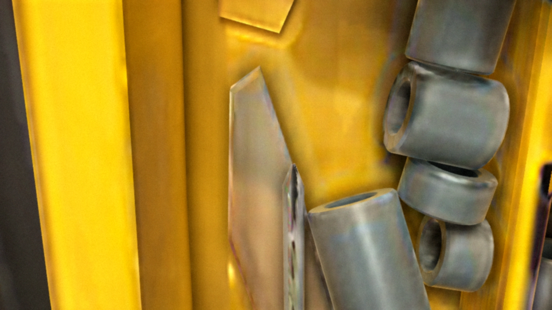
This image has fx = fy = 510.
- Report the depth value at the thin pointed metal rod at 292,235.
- 4.4 inches.
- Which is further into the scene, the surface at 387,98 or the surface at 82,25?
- The surface at 387,98.
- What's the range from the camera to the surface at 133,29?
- 2.8 inches.
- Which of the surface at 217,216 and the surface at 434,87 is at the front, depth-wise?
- The surface at 434,87.
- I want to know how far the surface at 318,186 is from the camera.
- 4.8 inches.
